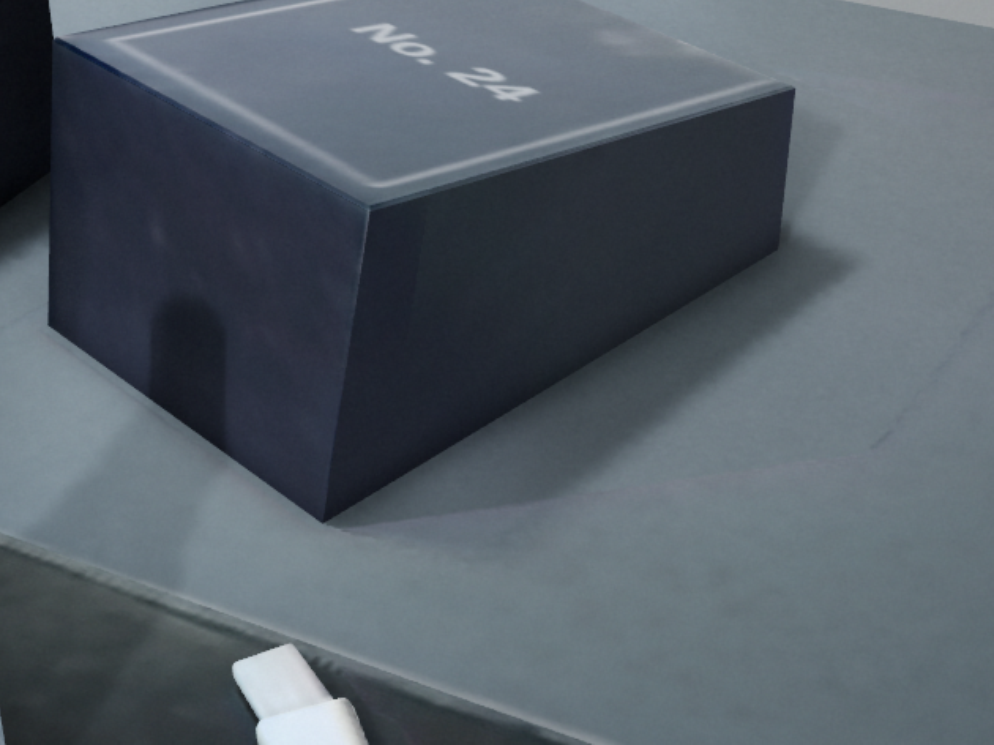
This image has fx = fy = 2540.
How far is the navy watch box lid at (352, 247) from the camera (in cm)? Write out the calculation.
Actual span ≈ 14.2 cm
Edges: (49, 307), (787, 163)
Span in pixels = √((787 − 49)² + (307 − 163)²) = 752 px
Distance = focal length × actual span ÷ span in pixels = 2540 × 14.2 ÷ 752 = 48.0 cm
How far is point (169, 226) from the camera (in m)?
0.456
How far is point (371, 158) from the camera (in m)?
0.430
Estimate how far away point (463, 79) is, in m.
0.466
